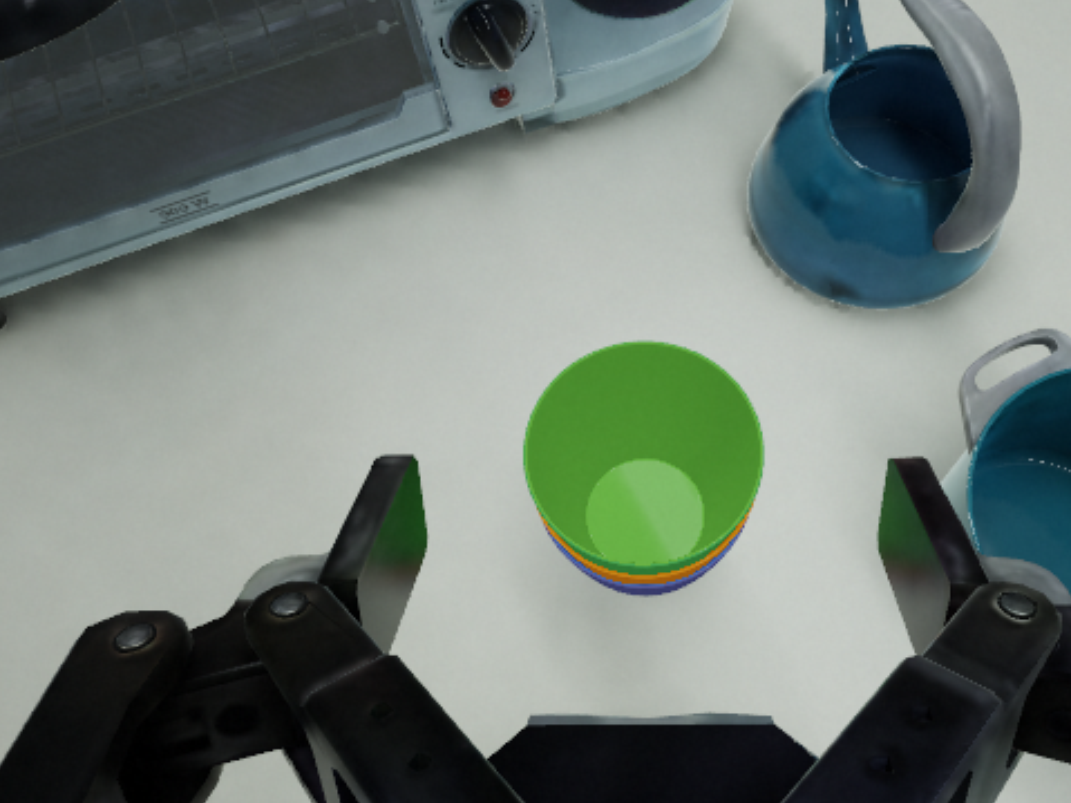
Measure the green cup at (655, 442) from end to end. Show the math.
Real size: about 8.1 cm
Edge pixels: (561, 537), (726, 372)
Size in the image = sqrt((726 - 561)^2 + (537 - 372)^2) = 233 px
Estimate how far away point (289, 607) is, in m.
0.123
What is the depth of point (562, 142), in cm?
48.0
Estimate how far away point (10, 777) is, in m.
0.100
